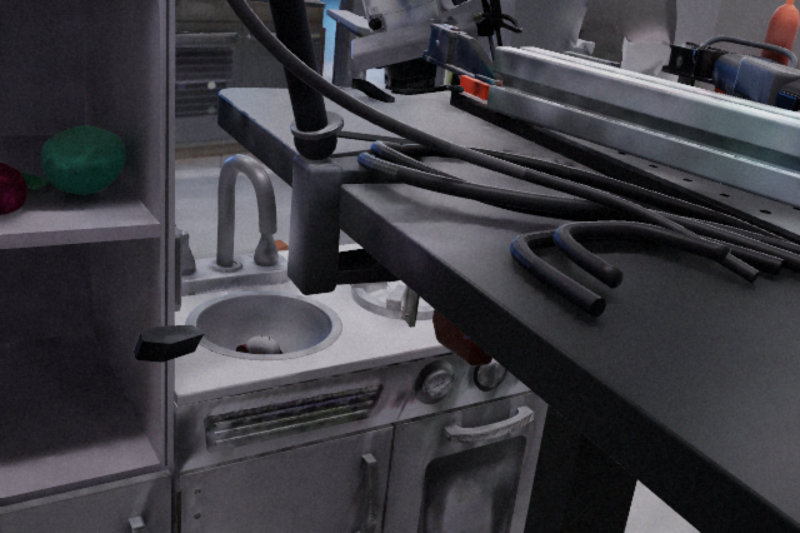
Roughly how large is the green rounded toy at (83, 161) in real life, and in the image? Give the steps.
Real size ≈ 6.1 cm
Edges: (83, 125), (83, 194)
Size in the image = 194 - 125 = 69 px
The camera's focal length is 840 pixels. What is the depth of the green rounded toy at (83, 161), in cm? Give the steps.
Distance = focal length × real size / size in the image = 840 × 6.1 / 69 = 74.3 cm
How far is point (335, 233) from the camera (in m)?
0.393
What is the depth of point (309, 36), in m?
0.356
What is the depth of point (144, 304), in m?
0.776
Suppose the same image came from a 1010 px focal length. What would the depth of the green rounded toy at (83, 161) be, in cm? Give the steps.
Distance = focal length × real size / size in the image = 1010 × 6.1 / 69 = 89.3 cm
